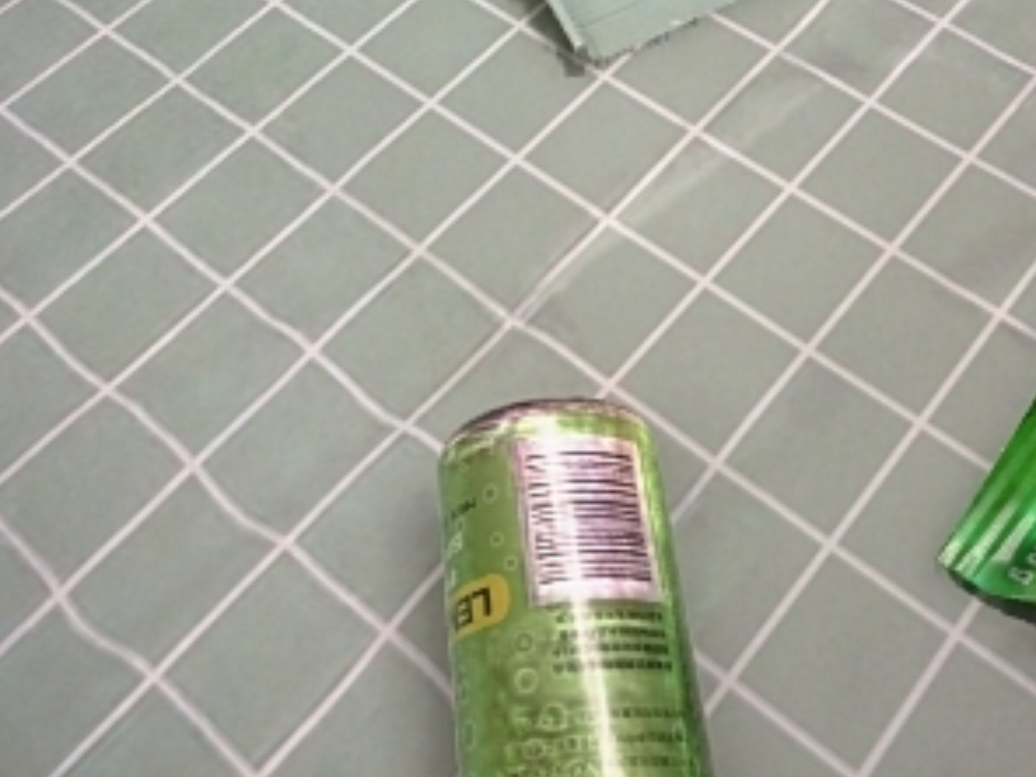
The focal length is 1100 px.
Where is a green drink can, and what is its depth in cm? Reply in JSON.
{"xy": [551, 600], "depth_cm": 23.5}
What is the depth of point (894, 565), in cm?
29.5
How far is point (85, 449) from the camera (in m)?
0.317
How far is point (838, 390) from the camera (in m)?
0.321
